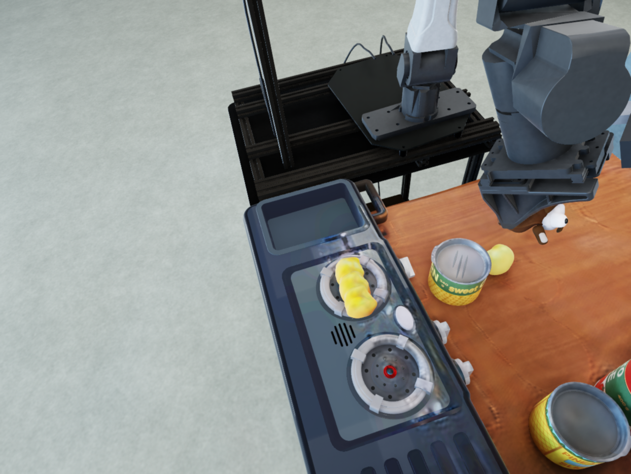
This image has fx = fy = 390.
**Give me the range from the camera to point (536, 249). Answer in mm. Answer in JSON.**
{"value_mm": 539}

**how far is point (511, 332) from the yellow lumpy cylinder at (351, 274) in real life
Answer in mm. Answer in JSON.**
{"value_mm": 208}

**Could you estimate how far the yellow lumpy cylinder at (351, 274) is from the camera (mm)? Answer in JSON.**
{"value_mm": 458}

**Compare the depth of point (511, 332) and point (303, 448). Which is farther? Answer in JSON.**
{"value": "point (511, 332)"}

